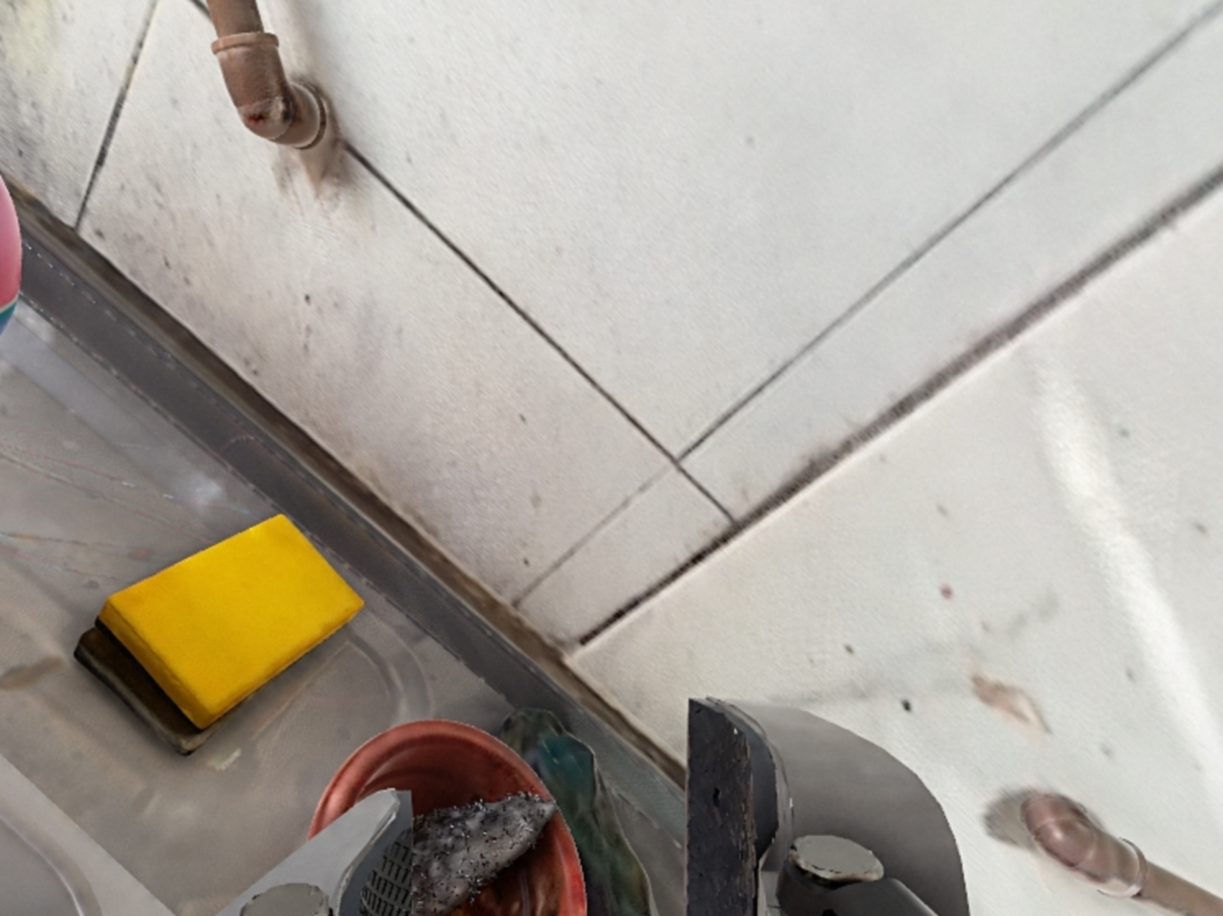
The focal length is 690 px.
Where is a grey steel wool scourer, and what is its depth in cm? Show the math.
Location: (450, 836)
Opposite edges: (441, 809), (493, 879)
Apparent span = √((493 − 441)² + (879 − 809)²) = 87 px
Physical span ≈ 3.7 cm
Depth = focal length × physical span / apparent span = 690 × 3.7 / 87 = 29.3 cm
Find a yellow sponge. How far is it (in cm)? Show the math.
Location: (243, 594)
Opposite edges: (141, 674), (312, 547)
Apparent span = √((312 − 141)² + (674 − 547)²) = 213 px
Physical span ≈ 11.3 cm
Depth = focal length × physical span / apparent span = 690 × 11.3 / 213 = 36.6 cm
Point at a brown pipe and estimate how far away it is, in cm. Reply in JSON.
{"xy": [284, 112], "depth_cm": 32.5}
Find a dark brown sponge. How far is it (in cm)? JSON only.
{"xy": [128, 685], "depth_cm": 32.1}
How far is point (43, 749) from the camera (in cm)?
29.8
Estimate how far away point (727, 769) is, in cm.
8.5
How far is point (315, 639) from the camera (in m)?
0.370
